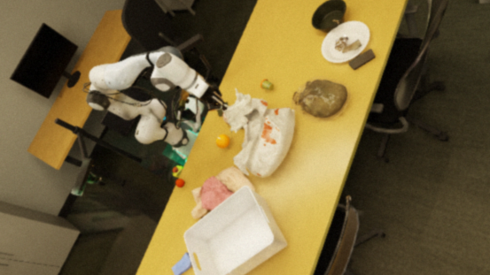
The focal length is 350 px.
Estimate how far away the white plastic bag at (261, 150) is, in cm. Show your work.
True size ≈ 32.5 cm
Edge pixels: (254, 174), (275, 108)
Size in the image = √((275 - 254)² + (174 - 108)²) = 69 px
Distance = focal length · true size / size in the image = 350 · 32.5 / 69 = 164.9 cm
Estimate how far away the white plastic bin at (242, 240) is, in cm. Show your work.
True size ≈ 40.0 cm
Edge pixels: (192, 265), (271, 212)
Size in the image = √((271 - 192)² + (265 - 212)²) = 95 px
Distance = focal length · true size / size in the image = 350 · 40.0 / 95 = 147.4 cm
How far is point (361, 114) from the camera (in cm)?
146.0
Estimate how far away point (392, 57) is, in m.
1.881
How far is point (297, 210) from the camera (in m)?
1.453
